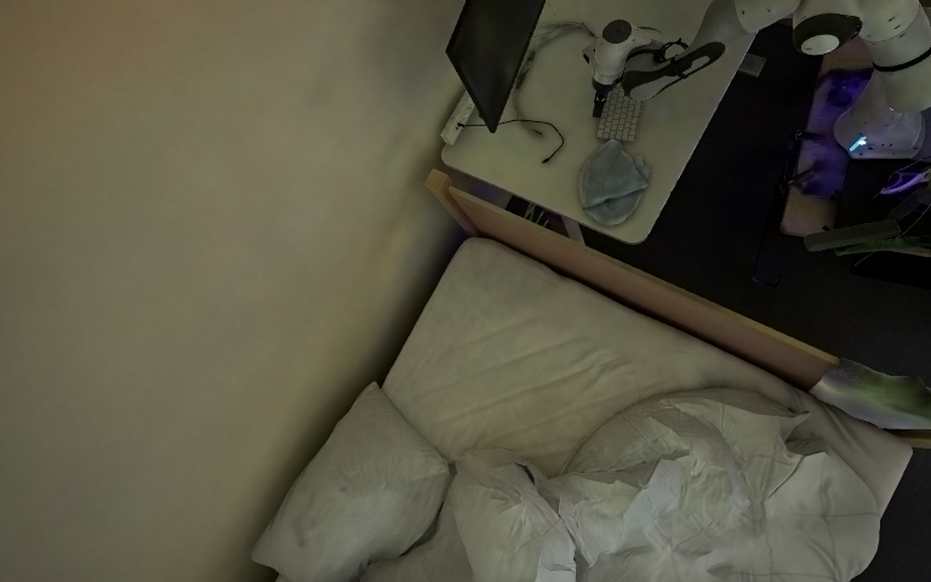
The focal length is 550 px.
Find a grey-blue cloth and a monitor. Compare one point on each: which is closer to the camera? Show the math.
Grey-blue cloth: at (605, 188), depth ≈ 161.5 cm
Monitor: at (493, 61), depth ≈ 144.6 cm
Depths: 144.6 < 161.5
Answer: monitor
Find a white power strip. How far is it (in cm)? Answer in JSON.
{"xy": [462, 115], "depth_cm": 177.8}
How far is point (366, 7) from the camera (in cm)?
130.4
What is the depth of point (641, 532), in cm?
158.9
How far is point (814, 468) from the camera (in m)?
1.496
